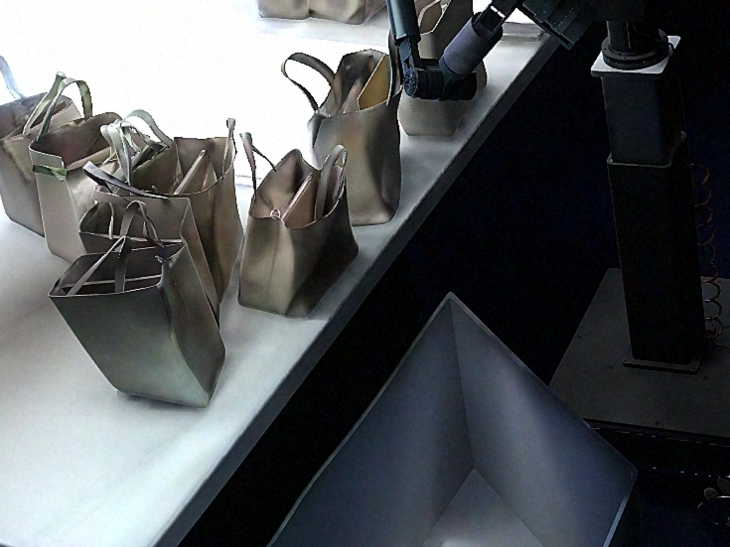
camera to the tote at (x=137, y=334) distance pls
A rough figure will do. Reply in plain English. Along the camera's viewing axis, the tote at (x=137, y=334) is 11 ft out.
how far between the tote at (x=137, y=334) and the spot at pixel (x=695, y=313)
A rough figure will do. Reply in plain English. The estimated distance from the spot at pixel (x=695, y=313) to the tote at (x=137, y=334) is 4 ft.
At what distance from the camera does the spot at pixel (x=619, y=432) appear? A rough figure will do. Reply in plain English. From the viewpoint of this photo, the spot at pixel (x=619, y=432) is 13 ft away.
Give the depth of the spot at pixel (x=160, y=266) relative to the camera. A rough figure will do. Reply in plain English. The spot at pixel (x=160, y=266) lies at roughly 11 ft from the camera.
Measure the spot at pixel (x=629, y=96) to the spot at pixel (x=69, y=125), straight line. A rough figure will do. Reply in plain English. Going straight from the spot at pixel (x=629, y=96) to the spot at pixel (x=69, y=125) covers 4 ft.
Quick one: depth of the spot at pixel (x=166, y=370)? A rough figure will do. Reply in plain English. The spot at pixel (x=166, y=370) sits 11 ft from the camera.
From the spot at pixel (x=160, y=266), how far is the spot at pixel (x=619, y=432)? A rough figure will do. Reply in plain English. The spot at pixel (x=160, y=266) and the spot at pixel (x=619, y=432) are 4 ft apart.
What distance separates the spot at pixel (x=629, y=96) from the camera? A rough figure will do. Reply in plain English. Along the camera's viewing axis, the spot at pixel (x=629, y=96) is 12 ft out.
